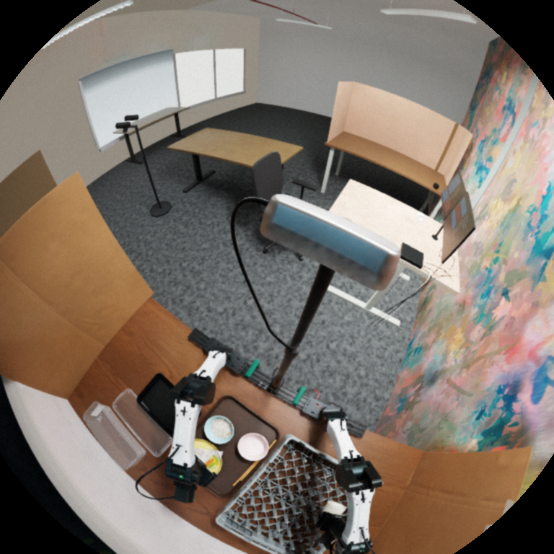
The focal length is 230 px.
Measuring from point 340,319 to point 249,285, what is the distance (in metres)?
1.795

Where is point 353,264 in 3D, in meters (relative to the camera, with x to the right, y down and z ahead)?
(0.042, -0.007, 0.120)

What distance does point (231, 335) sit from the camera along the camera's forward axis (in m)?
1.779

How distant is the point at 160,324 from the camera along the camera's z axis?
1.008 meters

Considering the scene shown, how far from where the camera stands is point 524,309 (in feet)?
1.844

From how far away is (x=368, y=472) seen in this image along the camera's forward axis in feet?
1.295

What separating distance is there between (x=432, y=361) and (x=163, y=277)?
2.408 meters

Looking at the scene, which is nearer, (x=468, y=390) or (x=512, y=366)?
(x=512, y=366)

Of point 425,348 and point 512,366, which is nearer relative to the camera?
point 512,366

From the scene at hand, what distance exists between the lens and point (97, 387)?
774mm

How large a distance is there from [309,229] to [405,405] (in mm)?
1668

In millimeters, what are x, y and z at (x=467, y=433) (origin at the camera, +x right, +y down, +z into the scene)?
(807, 660, 545)

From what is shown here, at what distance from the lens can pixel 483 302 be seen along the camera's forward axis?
0.938m

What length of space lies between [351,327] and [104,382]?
1.846 m

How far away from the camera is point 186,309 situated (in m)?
1.873

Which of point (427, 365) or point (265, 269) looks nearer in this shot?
point (427, 365)

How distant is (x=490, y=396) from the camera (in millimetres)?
552

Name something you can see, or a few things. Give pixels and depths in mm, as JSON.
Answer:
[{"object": "pale pink bowl", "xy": [258, 444], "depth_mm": 735}, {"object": "grey dishwasher rack", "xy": [226, 522], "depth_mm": 488}, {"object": "light blue bowl", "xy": [217, 441], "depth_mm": 713}, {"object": "clear plastic bin", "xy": [117, 438], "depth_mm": 654}]
